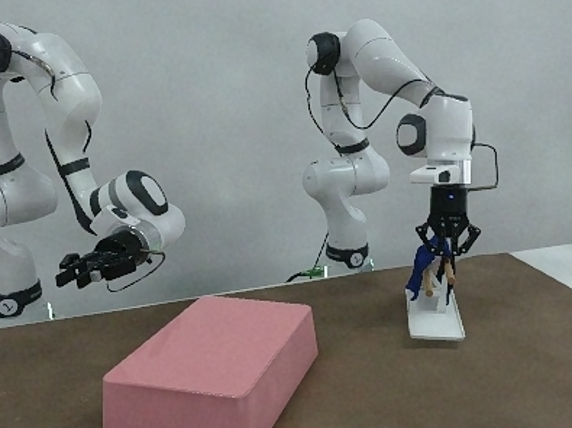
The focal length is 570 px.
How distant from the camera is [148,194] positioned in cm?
125.6

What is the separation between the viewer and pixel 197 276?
6.543 ft

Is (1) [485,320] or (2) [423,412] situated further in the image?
(1) [485,320]

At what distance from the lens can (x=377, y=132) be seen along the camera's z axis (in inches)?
79.02

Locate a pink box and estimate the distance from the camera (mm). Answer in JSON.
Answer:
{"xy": [199, 367], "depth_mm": 903}

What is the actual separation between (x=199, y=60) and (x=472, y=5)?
971 mm

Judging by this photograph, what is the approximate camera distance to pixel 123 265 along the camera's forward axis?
1.101 m

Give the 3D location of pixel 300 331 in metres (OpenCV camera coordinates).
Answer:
(0.030, 0.208, 1.025)

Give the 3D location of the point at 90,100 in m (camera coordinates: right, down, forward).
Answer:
(-0.387, -0.232, 1.256)

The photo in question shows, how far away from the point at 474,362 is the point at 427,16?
52.35 inches

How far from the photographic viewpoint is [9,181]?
135.9 cm

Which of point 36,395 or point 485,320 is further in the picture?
point 485,320

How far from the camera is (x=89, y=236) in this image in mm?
1881

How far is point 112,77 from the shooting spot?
1.777 m

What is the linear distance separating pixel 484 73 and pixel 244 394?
1648 millimetres

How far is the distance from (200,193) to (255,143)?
0.237 m

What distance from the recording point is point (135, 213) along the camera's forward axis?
126.5 centimetres

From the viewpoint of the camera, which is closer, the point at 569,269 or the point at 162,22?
the point at 569,269

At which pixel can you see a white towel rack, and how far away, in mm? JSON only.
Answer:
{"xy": [430, 307], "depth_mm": 1222}
